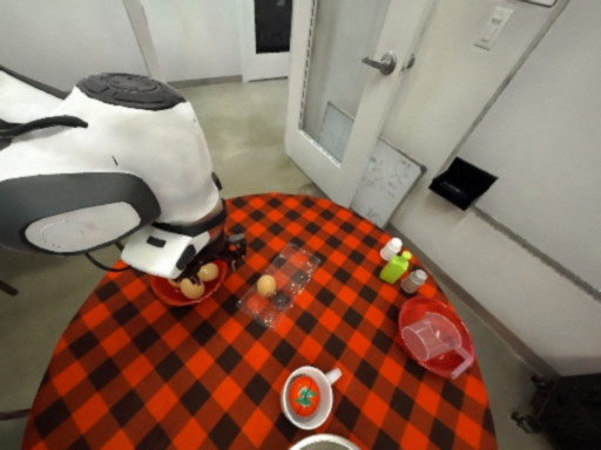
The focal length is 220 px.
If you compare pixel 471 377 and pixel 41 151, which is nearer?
pixel 41 151

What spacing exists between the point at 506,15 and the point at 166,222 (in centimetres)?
131.3

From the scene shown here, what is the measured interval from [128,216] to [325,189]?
174.2 cm

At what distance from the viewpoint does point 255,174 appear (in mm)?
1982

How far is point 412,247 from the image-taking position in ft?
5.16

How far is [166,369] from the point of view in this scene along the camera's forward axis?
44.2 centimetres

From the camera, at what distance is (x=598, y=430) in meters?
0.82

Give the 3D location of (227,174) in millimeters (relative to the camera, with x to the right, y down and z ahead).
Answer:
(-639, -445, 1939)

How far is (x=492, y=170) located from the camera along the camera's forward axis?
1019 millimetres

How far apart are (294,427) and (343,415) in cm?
9.6

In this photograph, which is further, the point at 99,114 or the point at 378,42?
the point at 378,42

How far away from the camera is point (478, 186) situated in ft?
3.53

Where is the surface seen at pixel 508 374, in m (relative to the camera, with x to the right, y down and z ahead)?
(1.108, 0.796, 1.184)

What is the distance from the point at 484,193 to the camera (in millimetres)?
1073

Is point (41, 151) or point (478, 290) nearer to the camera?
point (41, 151)

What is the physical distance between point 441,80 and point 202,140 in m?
1.29

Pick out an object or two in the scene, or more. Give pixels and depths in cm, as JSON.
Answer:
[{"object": "clear plastic egg carton", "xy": [270, 313], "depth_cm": 52.2}, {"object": "red tomato toy", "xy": [296, 391], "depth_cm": 40.1}, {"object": "grey shaker", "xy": [413, 285], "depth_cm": 57.9}, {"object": "light green bottle", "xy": [397, 265], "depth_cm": 55.7}]

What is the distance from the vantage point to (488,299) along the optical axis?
1.27 metres
